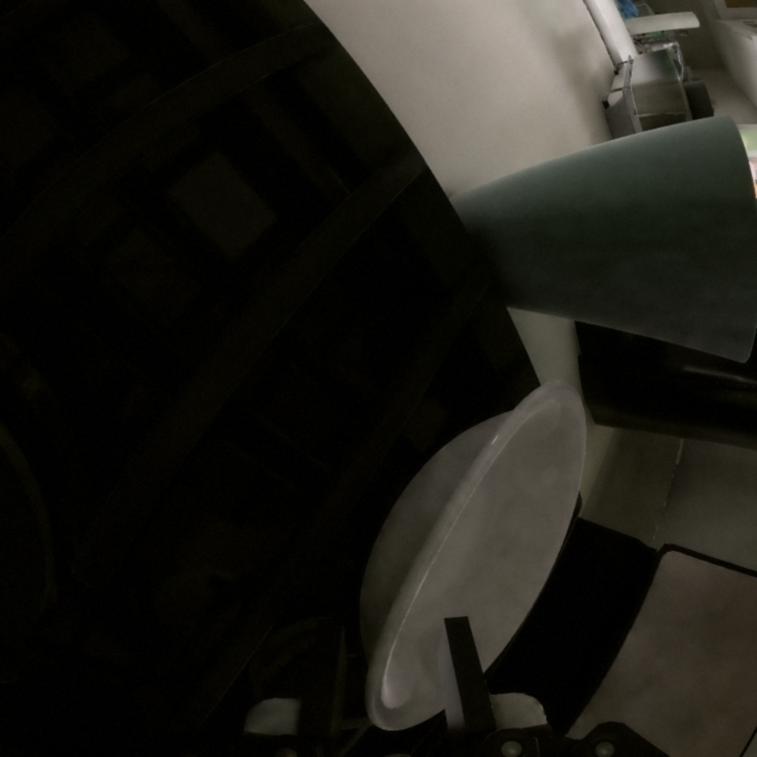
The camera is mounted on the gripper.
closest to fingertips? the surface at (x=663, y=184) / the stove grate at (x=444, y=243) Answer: The stove grate
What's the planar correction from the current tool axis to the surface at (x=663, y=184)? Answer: Right: 76 mm and up: 130 mm
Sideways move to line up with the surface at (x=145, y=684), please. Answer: Left: 121 mm
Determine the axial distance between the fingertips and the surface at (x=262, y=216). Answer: 44 mm
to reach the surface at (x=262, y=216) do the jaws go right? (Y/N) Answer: N
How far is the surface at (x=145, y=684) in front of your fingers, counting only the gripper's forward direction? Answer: 13 mm
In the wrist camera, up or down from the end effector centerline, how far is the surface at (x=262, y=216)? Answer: Up: 121 mm
